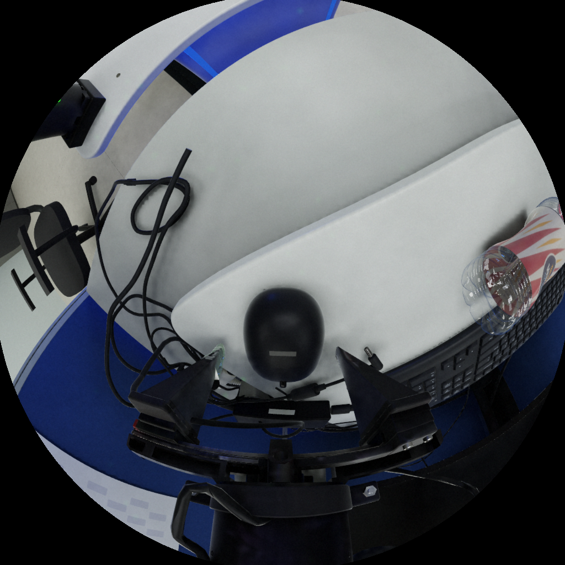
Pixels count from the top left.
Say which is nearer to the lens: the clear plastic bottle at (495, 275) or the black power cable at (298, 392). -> clear plastic bottle
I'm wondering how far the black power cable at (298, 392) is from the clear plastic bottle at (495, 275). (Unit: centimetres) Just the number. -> 21.8
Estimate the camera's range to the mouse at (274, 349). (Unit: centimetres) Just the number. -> 12.1
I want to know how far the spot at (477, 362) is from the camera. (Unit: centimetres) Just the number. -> 16.2
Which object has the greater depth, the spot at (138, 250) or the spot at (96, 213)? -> spot at (96, 213)
